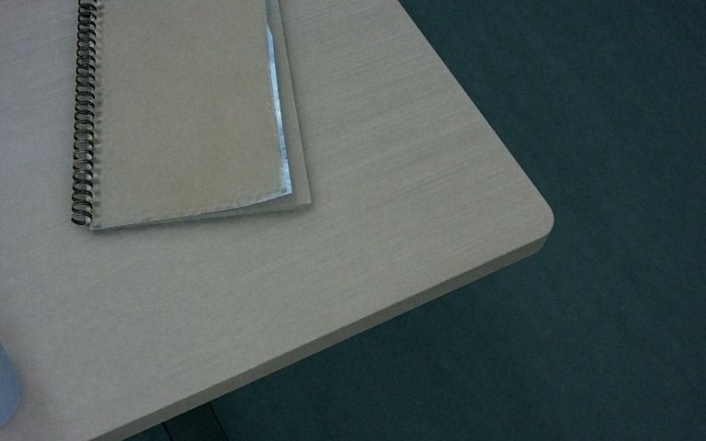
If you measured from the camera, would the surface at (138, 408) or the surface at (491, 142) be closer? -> the surface at (138, 408)
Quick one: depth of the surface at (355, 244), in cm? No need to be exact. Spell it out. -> sixty-seven centimetres
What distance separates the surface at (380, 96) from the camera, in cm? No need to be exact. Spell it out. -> seventy-four centimetres
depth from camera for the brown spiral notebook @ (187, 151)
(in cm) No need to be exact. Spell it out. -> sixty-eight centimetres
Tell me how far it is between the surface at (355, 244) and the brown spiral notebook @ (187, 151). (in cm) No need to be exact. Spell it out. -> fourteen centimetres
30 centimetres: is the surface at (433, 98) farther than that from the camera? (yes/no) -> yes
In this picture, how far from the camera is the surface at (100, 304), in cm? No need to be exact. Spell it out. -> sixty-three centimetres
